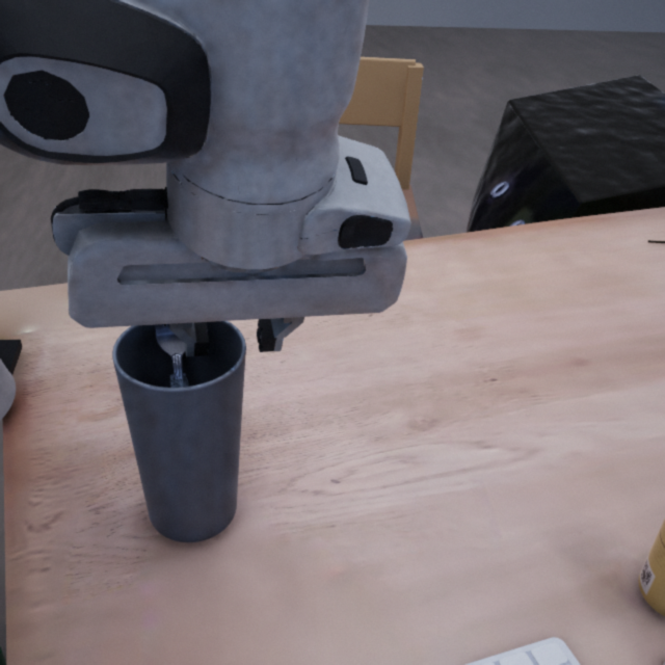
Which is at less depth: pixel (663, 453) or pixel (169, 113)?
pixel (169, 113)
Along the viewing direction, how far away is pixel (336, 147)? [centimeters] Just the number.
38.1
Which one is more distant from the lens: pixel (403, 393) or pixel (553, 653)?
pixel (403, 393)
